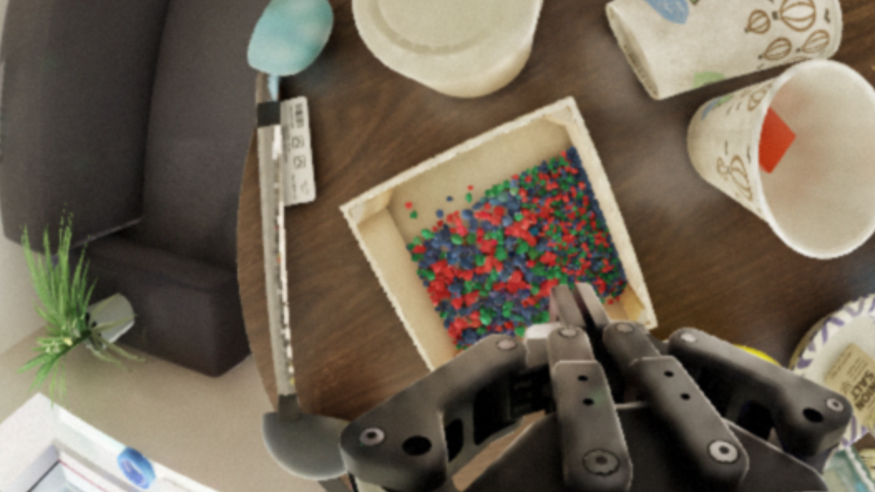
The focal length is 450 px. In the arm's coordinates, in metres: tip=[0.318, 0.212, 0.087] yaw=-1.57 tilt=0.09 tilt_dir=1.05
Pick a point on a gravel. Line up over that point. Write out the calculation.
Gravel: at (467, 318)
Where the gripper would land: (550, 236)
Error right in the image ≈ -0.054 m
Error up in the image ≈ -0.054 m
Image right, in the arm's axes = (cos(yaw), sin(yaw)) = (cos(-1.57), sin(-1.57)) = (0.001, -1.000)
Image up, in the arm's axes = (-sin(yaw), cos(yaw)) = (1.000, 0.001)
Move = error right × image right + error up × image up = -0.054 × (0.001, -1.000) + (-0.054) × (1.000, 0.001) = (-0.054, 0.054) m
Target = tip + move = (0.318, 0.212) + (-0.054, 0.054) = (0.264, 0.266) m
Distance to move = √((-0.054)² + 0.054²) = 0.076 m
Lined up before moving (within 0.02 m)? 0.076 ≥ 0.02, so no
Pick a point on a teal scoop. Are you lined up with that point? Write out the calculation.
Teal scoop: at (278, 34)
Where the gripper would land: (550, 236)
Error right in the image ≈ -0.148 m
Error up in the image ≈ 0.132 m
Image right, in the arm's axes = (cos(yaw), sin(yaw)) = (cos(-1.57), sin(-1.57)) = (0.001, -1.000)
Image up, in the arm's axes = (-sin(yaw), cos(yaw)) = (1.000, 0.001)
Move = error right × image right + error up × image up = -0.148 × (0.001, -1.000) + 0.132 × (1.000, 0.001) = (0.132, 0.148) m
Target = tip + move = (0.318, 0.212) + (0.132, 0.148) = (0.450, 0.360) m
Distance to move = √(0.132² + 0.148²) = 0.198 m
Lined up (within 0.02 m)? 0.198 ≥ 0.02, so no
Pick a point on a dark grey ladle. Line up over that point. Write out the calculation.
Dark grey ladle: at (279, 170)
Where the gripper would land: (550, 236)
Error right in the image ≈ -0.176 m
Error up in the image ≈ 0.051 m
Image right, in the arm's axes = (cos(yaw), sin(yaw)) = (cos(-1.57), sin(-1.57)) = (0.001, -1.000)
Image up, in the arm's axes = (-sin(yaw), cos(yaw)) = (1.000, 0.001)
Move = error right × image right + error up × image up = -0.176 × (0.001, -1.000) + 0.051 × (1.000, 0.001) = (0.051, 0.176) m
Target = tip + move = (0.318, 0.212) + (0.051, 0.176) = (0.369, 0.388) m
Distance to move = √(0.051² + 0.176²) = 0.183 m
Lined up before moving (within 0.02 m)? 0.183 ≥ 0.02, so no
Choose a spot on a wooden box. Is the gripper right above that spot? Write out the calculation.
Wooden box: at (457, 172)
Where the gripper would land: (550, 236)
Error right in the image ≈ -0.058 m
Error up in the image ≈ 0.041 m
Image right, in the arm's axes = (cos(yaw), sin(yaw)) = (cos(-1.57), sin(-1.57)) = (0.001, -1.000)
Image up, in the arm's axes = (-sin(yaw), cos(yaw)) = (1.000, 0.001)
Move = error right × image right + error up × image up = -0.058 × (0.001, -1.000) + 0.041 × (1.000, 0.001) = (0.041, 0.058) m
Target = tip + move = (0.318, 0.212) + (0.041, 0.058) = (0.359, 0.270) m
Distance to move = √(0.041² + 0.058²) = 0.071 m
Lined up (within 0.02 m)? 0.071 ≥ 0.02, so no
